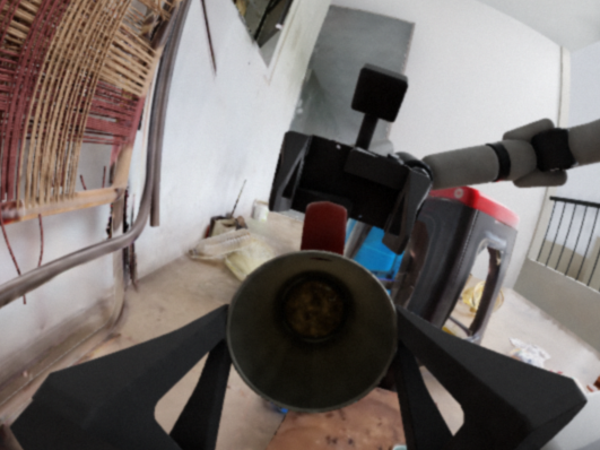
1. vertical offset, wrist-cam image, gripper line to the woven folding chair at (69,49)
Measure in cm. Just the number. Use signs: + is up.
20.7
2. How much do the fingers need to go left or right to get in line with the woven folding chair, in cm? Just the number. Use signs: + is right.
-29.0
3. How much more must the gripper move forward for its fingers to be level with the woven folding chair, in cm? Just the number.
14.8
